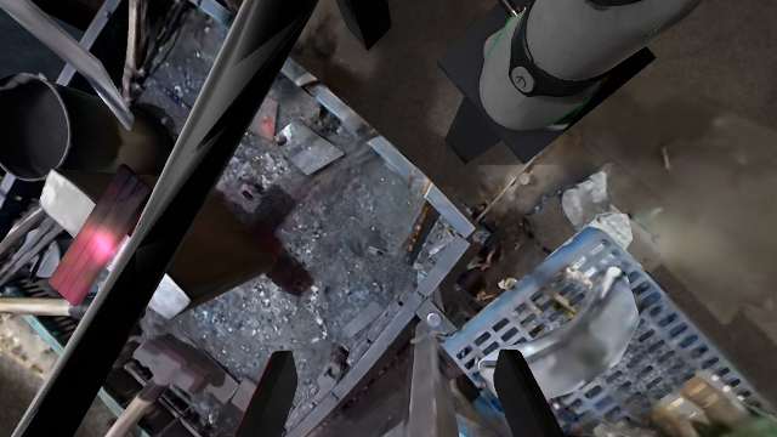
Along the gripper's pointing direction, how far is the fingertip plane from the spot at (529, 154) (centimetres)? 33.4 centimetres
Along the gripper's pointing direction, how far is the fingertip plane from the spot at (487, 392) (centimetres)? 16.5 centimetres
Along the gripper's pointing direction, how far is the fingertip plane from the spot at (560, 312) (centimetres)? 20.8 centimetres
